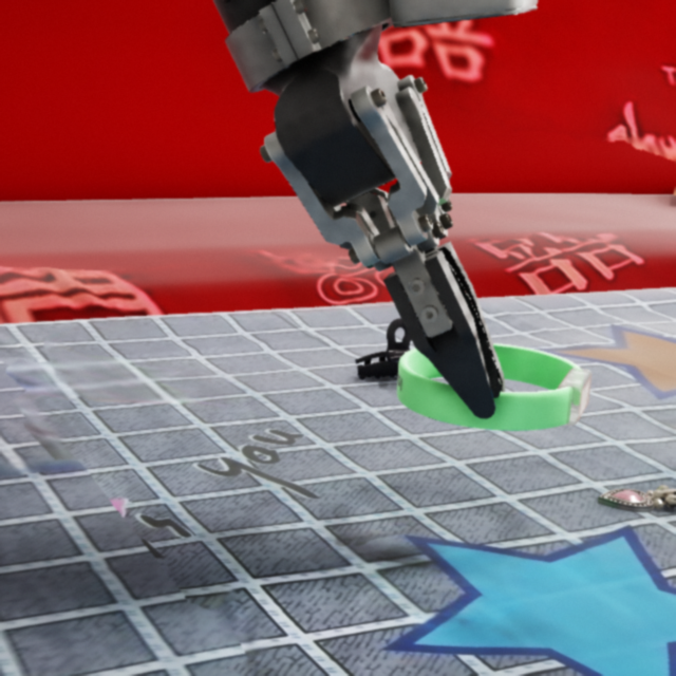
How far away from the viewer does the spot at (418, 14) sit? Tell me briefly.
The spot at (418, 14) sits about 38.5 centimetres away.

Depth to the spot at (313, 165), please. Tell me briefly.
Depth: 38.7 centimetres.

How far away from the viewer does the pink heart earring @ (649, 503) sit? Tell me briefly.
Depth: 49.6 centimetres.

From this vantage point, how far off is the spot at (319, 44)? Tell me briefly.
The spot at (319, 44) sits about 39.0 centimetres away.

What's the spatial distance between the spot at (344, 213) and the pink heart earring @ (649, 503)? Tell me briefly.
Around 18.8 centimetres, point to point.

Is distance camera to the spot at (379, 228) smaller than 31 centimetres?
no

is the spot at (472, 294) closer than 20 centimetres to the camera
no

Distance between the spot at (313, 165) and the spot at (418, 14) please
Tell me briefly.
The distance is about 5.7 centimetres.

